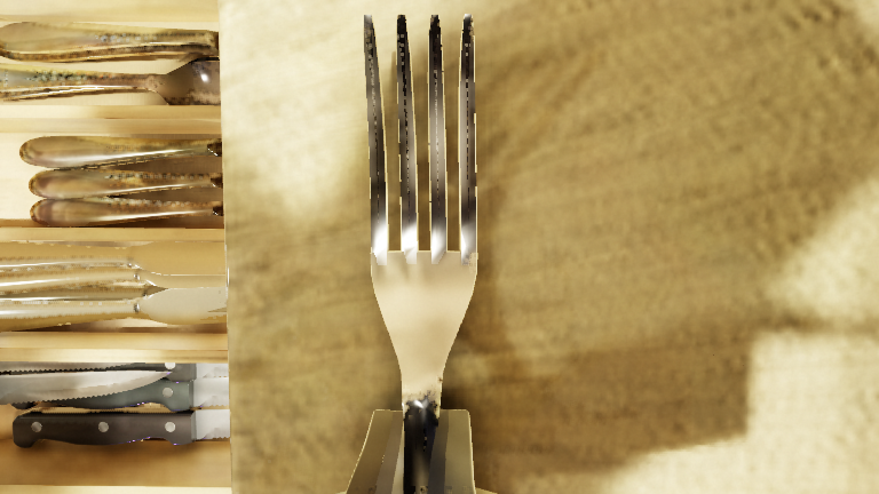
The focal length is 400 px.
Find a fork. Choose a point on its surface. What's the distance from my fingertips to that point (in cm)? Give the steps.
Where the fingertips would meet: at (423, 452), depth ≈ 8.9 cm
Fork: at (430, 287), depth ≈ 9.0 cm
Ahead = object depth - fingertip depth = 9.0 - 8.9 = 0.1 cm
Right of the fingertips ≈ 0.2 cm
Down from the fingertips ≈ -3.7 cm
Total distance = sqrt(ahead^2 + right^2 + down^2) = sqrt(0.1^2 + 0.2^2 + (-3.7)^2) = 3.7 cm
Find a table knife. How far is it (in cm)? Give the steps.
Location: (119, 292)
Opposite edges: (7, 294), (158, 291)
Size in the image = sqrt((158 - 7)^2 + (294 - 291)^2) = 151 px
True size ≈ 8.5 cm
Distance from the camera = focal length * true size / size in the image = 400 * 8.5 / 151 = 22.5 cm
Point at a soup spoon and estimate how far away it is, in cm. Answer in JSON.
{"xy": [41, 34], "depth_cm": 21.2}
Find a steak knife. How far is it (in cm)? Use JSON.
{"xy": [176, 425], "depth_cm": 23.2}
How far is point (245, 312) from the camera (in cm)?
9.4
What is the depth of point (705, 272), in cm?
9.2
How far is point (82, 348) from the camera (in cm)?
19.9
